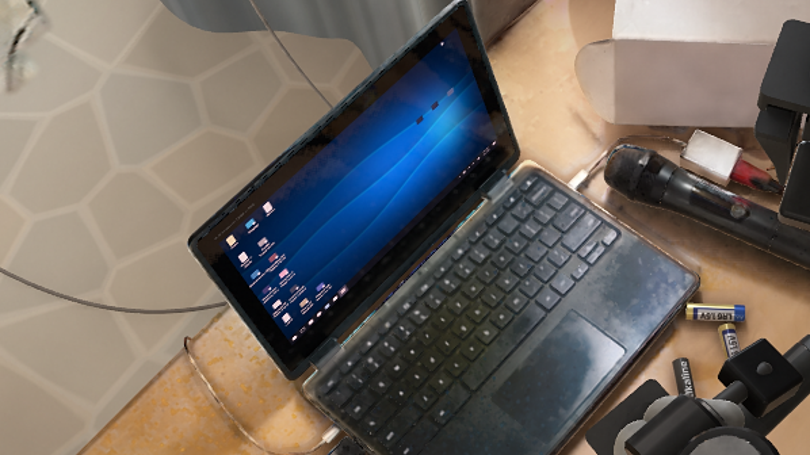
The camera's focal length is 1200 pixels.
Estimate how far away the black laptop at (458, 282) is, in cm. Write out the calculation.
Real span ≈ 33.1 cm
Opposite edges: (315, 122), (585, 423)
Span in the image = √((585 - 315)² + (423 - 122)²) = 404 px
Depth = focal length · real span / span in the image = 1200 · 33.1 / 404 = 98.3 cm
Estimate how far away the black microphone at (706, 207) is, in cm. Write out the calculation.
Real span ≈ 16.2 cm
Opposite edges: (608, 158), (772, 240)
Span in the image = √((772 - 608)² + (240 - 158)²) = 183 px
Depth = focal length · real span / span in the image = 1200 · 16.2 / 183 = 106.2 cm
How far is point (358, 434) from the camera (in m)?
0.997
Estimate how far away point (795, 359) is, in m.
0.883
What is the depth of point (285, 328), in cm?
99.0
